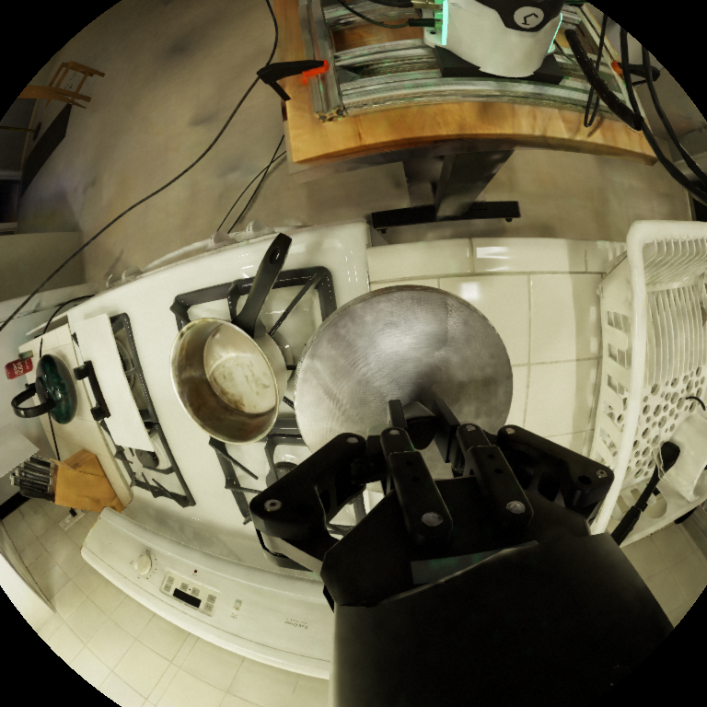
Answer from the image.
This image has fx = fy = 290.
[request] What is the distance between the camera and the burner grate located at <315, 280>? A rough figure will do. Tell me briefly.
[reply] It's roughly 13 inches from the lens.
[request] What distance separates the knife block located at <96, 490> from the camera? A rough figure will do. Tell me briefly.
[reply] The camera is 22 inches from the knife block located at <96, 490>.
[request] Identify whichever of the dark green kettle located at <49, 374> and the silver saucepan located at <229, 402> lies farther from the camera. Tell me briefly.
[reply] The dark green kettle, it's more distant.
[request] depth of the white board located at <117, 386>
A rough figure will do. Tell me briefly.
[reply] Its depth is about 17 inches.
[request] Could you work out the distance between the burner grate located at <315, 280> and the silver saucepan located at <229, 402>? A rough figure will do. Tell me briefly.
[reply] That's roughly 8 inches.
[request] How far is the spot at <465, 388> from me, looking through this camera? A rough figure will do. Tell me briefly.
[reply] The depth is 7 inches.
